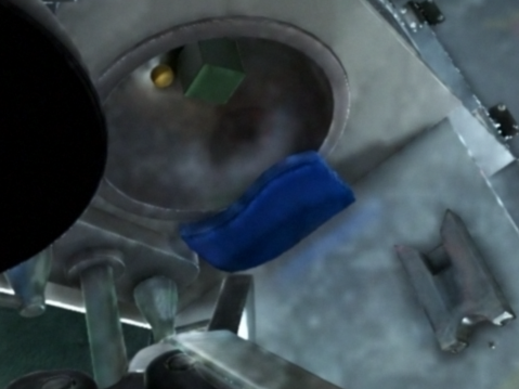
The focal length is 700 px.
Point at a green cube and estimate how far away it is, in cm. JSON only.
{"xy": [202, 66], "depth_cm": 41.3}
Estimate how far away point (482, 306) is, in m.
0.40
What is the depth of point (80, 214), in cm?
29.0
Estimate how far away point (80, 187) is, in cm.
29.1
